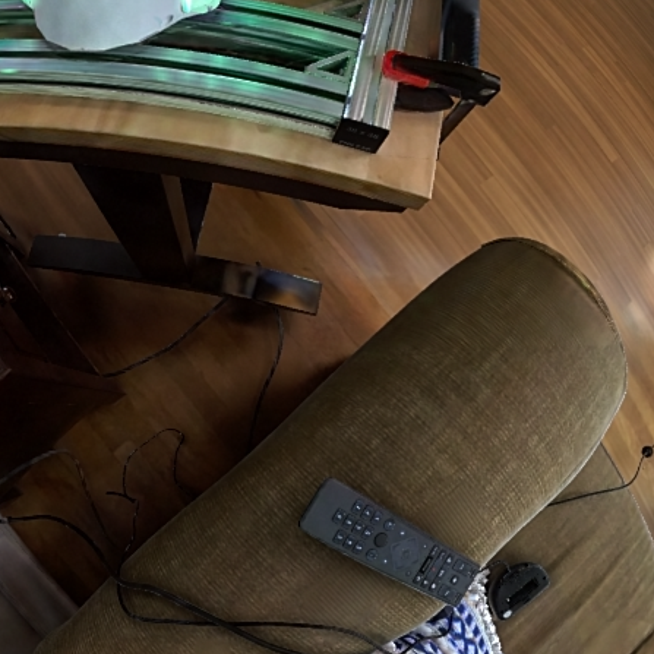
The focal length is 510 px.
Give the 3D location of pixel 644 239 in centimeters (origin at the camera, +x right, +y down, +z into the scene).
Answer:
(99.7, -31.6, 138.8)

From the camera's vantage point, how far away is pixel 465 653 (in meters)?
0.528

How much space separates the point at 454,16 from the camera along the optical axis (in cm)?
43.7

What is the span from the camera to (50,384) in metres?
0.559

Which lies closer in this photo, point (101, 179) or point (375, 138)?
point (375, 138)

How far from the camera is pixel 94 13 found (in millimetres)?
306

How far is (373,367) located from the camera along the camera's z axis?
1.521 feet

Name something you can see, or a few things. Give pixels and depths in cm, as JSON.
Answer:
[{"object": "black cable", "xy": [204, 613], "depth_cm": 34.4}, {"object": "dark grey remote control", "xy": [334, 520], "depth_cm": 34.9}]

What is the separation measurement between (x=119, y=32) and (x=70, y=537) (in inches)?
40.28

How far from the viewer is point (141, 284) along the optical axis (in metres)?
1.086

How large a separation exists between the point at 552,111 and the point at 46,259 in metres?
1.440

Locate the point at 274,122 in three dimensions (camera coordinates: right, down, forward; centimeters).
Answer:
(-4.4, -17.4, 40.6)

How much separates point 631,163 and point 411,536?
1593 mm

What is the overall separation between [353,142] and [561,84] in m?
1.407

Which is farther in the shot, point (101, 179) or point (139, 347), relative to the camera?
point (139, 347)

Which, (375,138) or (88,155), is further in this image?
(88,155)

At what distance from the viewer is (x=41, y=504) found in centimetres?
96.4

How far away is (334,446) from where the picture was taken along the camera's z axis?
415 mm
